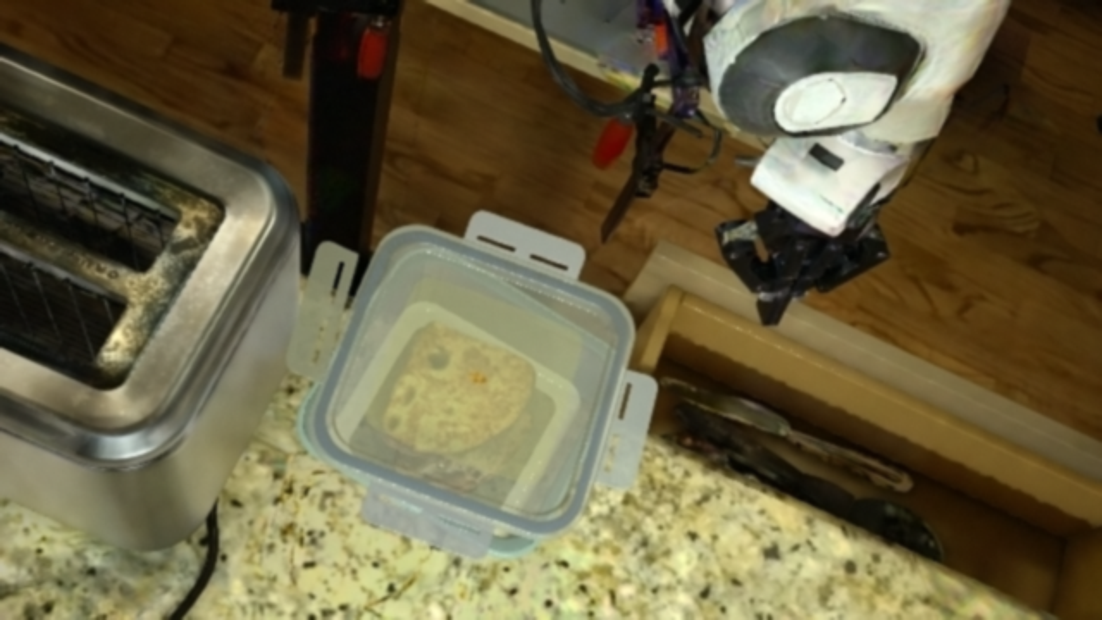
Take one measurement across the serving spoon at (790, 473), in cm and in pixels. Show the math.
Physical size ≈ 24.6 cm
Opposite edges: (676, 418), (941, 547)
Apparent size = √((941 − 676)² + (547 − 418)²) = 295 px
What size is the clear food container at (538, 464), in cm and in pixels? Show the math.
Physical size ≈ 21.3 cm
Opposite edges: (308, 425), (635, 339)
Apparent size = √((635 − 308)² + (425 − 339)²) = 338 px
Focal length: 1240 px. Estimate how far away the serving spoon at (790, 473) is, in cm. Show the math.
Distance = focal length × physical size ÷ apparent size = 1240 × 24.6 ÷ 295 = 103.4 cm
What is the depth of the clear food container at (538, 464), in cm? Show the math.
Distance = focal length × physical size ÷ apparent size = 1240 × 21.3 ÷ 338 = 78.1 cm
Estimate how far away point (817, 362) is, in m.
0.98
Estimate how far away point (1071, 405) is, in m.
2.02
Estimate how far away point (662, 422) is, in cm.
104.3
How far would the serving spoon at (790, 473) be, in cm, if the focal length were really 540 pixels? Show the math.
Distance = focal length × physical size ÷ apparent size = 540 × 24.6 ÷ 295 = 45.0 cm
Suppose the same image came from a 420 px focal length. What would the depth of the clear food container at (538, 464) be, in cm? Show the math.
Distance = focal length × physical size ÷ apparent size = 420 × 21.3 ÷ 338 = 26.5 cm
